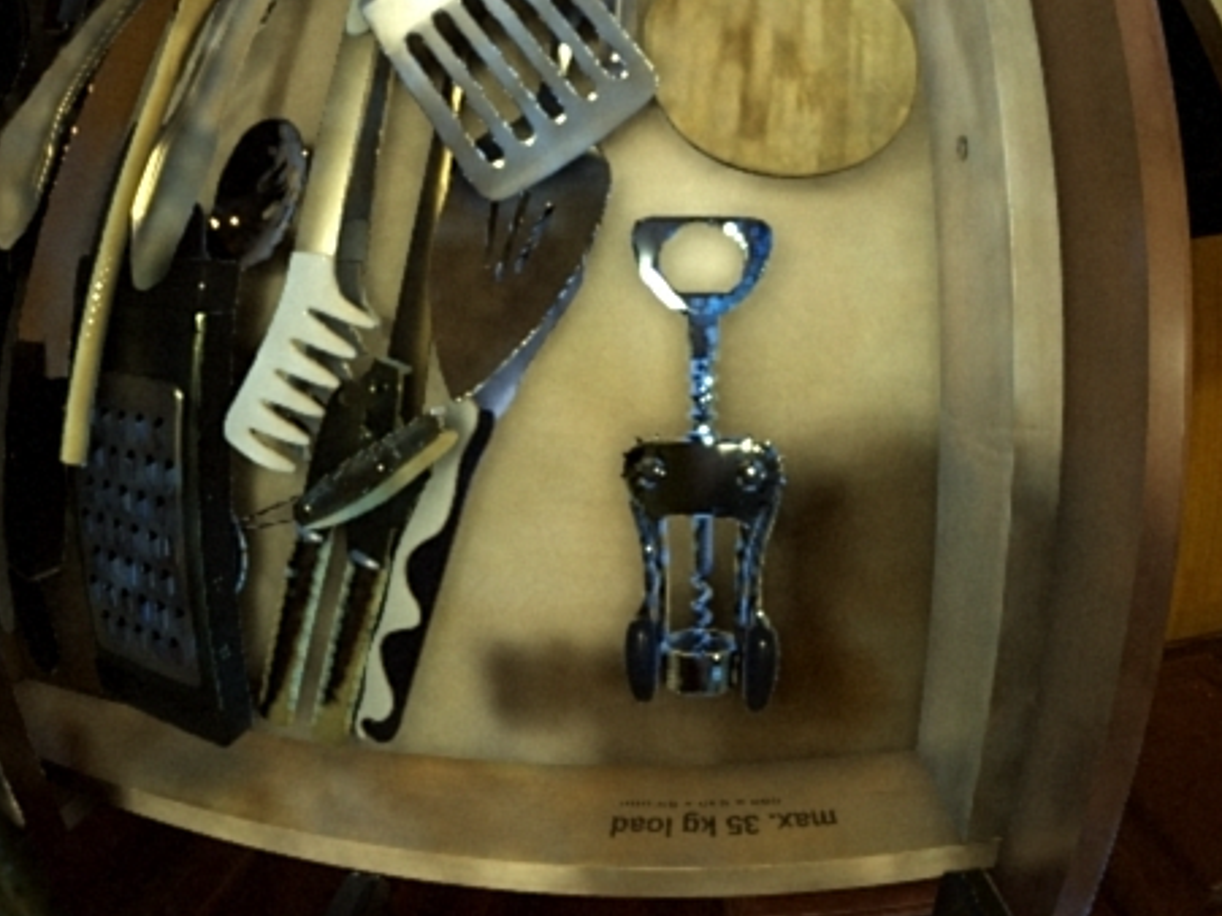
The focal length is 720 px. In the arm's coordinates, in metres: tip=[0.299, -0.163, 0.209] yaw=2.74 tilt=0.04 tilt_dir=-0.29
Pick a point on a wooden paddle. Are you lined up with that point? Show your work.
Wooden paddle: pixel (844, 71)
Where the gripper would land: (682, 565)
Gap right in the picture ≈ 0.059 m
Gap up in the picture ≈ 0.188 m
Picture right, in the arm's axes = (cos(yaw), sin(yaw)) = (cos(2.74), sin(2.74)) = (-0.920, 0.391)
Picture up, in the arm's axes = (-sin(yaw), cos(yaw)) = (-0.391, -0.920)
Move = gap right × picture right + gap up × picture up = 0.059 × (-0.920, 0.391) + 0.188 × (-0.391, -0.920) = (-0.128, -0.150) m
Target = tip + move = (0.299, -0.163) + (-0.128, -0.150) = (0.171, -0.313) m
Distance to move = √((-0.128)² + (-0.150)²) = 0.197 m
Lined up (within 0.02 m)? 0.197 ≥ 0.02, so no
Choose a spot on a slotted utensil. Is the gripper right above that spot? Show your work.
Slotted utensil: pixel (356, 107)
Where the gripper would land: (682, 565)
Gap right in the picture ≈ -0.117 m
Gap up in the picture ≈ 0.173 m
Picture right, in the arm's axes = (cos(yaw), sin(yaw)) = (cos(2.74), sin(2.74)) = (-0.920, 0.391)
Picture up, in the arm's axes = (-sin(yaw), cos(yaw)) = (-0.391, -0.920)
Move = gap right × picture right + gap up × picture up = -0.117 × (-0.920, 0.391) + 0.173 × (-0.391, -0.920) = (0.040, -0.205) m
Target = tip + move = (0.299, -0.163) + (0.040, -0.205) = (0.339, -0.368) m
Distance to move = √(0.040² + (-0.205)²) = 0.209 m
Lined up (within 0.02 m)? 0.209 ≥ 0.02, so no
